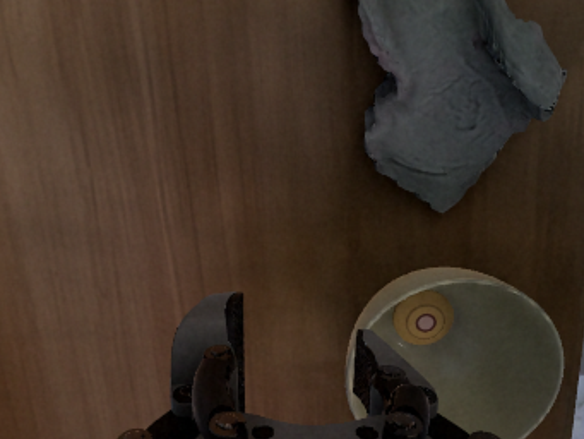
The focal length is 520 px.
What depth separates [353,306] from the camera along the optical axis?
33.5 centimetres

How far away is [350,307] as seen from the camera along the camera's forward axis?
336 mm

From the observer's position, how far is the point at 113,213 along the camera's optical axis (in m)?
0.310

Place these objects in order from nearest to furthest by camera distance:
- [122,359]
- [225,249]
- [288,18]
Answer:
1. [288,18]
2. [225,249]
3. [122,359]

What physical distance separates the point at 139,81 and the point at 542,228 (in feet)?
0.839

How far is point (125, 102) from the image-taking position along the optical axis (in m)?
0.289

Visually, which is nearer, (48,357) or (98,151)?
(98,151)

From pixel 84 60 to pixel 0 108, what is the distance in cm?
5.7

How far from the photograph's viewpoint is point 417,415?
13.1cm

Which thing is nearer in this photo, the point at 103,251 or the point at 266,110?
the point at 266,110

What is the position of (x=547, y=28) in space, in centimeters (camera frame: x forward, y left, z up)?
(28.5, -14.0, 10.5)

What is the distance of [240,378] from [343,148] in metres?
0.157

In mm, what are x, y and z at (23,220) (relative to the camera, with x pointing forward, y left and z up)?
(309, 164, 0)

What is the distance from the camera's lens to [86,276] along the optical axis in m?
0.323

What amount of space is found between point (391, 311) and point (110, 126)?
0.204 metres

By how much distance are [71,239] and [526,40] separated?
270 mm

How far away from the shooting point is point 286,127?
0.297 m

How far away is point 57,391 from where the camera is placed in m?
0.349

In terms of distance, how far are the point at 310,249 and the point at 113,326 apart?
0.138 m

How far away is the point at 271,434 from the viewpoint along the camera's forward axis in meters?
0.129

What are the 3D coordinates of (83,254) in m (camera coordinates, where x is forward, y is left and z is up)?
(0.318, 0.130, -0.022)

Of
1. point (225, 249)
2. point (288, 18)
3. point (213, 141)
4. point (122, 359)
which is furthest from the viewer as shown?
point (122, 359)

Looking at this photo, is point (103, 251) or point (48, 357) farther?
point (48, 357)
